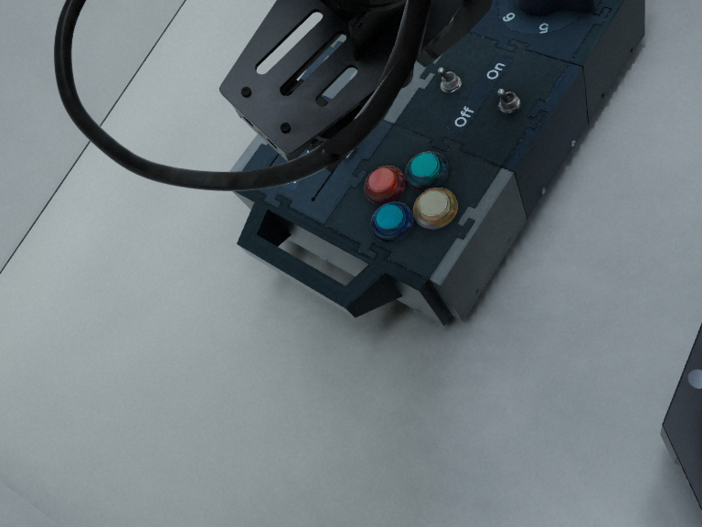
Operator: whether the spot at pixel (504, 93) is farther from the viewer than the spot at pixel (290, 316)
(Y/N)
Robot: N
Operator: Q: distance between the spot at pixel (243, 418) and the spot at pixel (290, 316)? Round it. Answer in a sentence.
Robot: A string stretched from the spot at pixel (243, 418) to the spot at pixel (290, 316) would measure 10 centimetres.
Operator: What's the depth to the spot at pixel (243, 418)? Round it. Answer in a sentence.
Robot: The camera sees the spot at pixel (243, 418) at a depth of 58 centimetres.
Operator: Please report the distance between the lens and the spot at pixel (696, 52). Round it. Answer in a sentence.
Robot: From where the picture was taken, the spot at pixel (696, 52) is about 57 centimetres away.
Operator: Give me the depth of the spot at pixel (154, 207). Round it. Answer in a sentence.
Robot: The camera is separated from the spot at pixel (154, 207) by 72 centimetres.
